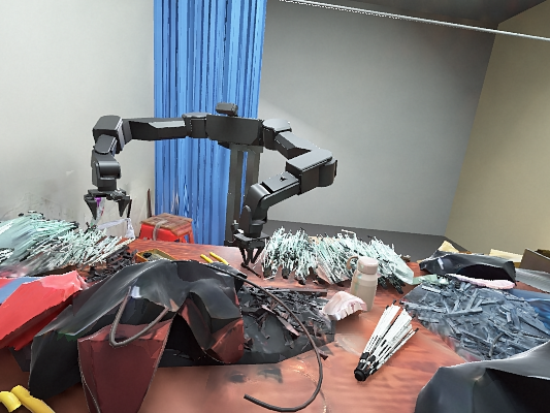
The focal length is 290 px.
> Please identify which of the surface at (97,124) and the crumpled black bag at (91,341) is nearest the camera.
crumpled black bag at (91,341)
> Which is farther away in this picture, the surface at (106,122) or the surface at (12,310)?
surface at (106,122)
> Report the depth difference of the surface at (235,172) with respect to the red bag at (18,327). In inches, please.
38.2
> what depth is the surface at (539,382) at
In inches, please.
17.4
> The surface at (478,400) or the surface at (111,165): which one is nearer the camera?
surface at (478,400)
> Tell me how far it is between the red bag at (18,327) and the surface at (235,172). In inches, please.
42.0
> Find the real distance, not the image one, between the surface at (478,400) and the surface at (97,124). In inches, please.
54.8
